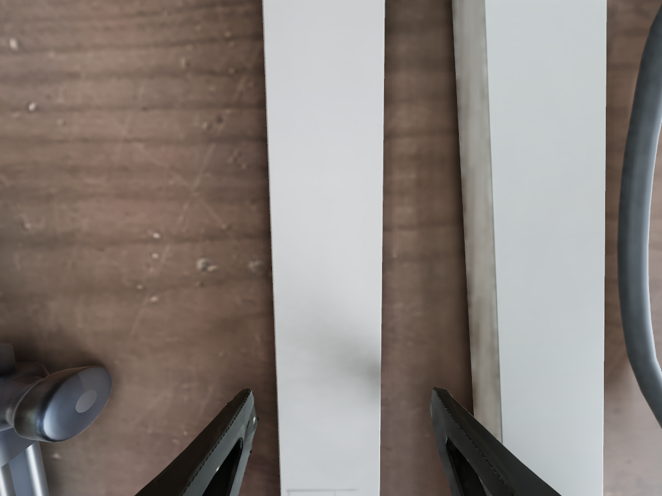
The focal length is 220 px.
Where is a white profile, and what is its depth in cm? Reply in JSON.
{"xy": [326, 156], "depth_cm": 7.9}
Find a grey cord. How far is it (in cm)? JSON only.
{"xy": [640, 177], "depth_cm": 9.1}
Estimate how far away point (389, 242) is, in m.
0.10
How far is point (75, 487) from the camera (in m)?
0.11
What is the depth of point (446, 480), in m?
0.11
